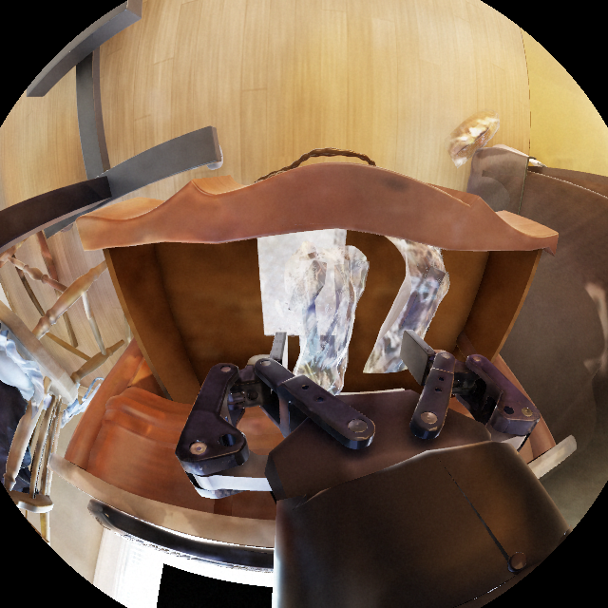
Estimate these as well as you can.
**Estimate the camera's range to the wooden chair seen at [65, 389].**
13.1 in.

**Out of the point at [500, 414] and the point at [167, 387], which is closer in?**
The point at [500, 414].

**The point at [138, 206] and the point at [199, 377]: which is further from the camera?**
The point at [199, 377].

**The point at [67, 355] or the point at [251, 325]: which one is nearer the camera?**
The point at [251, 325].

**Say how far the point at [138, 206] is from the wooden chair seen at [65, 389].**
20.2 in.

